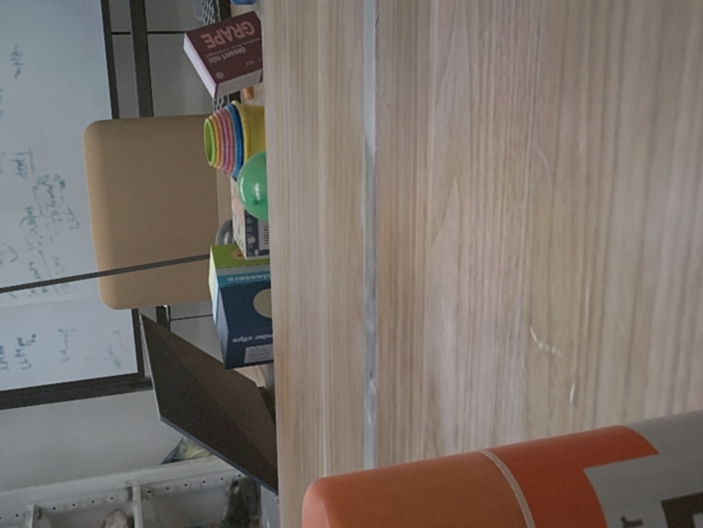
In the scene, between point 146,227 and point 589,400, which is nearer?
point 589,400

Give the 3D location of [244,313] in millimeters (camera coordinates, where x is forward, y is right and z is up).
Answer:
(922, -121, -56)

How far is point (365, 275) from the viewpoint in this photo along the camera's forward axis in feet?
1.43

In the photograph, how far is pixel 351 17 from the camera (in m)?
0.42

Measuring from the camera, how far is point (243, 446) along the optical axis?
36.24 inches

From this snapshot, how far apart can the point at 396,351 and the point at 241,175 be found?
0.43 metres

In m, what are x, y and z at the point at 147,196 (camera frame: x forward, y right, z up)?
(1.806, -0.452, 0.149)

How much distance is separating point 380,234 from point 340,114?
0.09 meters

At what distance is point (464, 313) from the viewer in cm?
31.8

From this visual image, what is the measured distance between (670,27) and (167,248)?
174.0 cm

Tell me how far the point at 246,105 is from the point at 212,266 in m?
0.20

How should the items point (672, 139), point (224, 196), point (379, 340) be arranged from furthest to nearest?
point (224, 196), point (379, 340), point (672, 139)

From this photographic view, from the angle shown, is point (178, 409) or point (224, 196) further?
point (224, 196)

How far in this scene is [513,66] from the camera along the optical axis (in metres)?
0.26

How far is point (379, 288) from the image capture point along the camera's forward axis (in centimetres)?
41.7

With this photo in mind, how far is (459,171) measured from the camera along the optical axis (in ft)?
1.01

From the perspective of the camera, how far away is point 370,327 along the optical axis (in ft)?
1.44
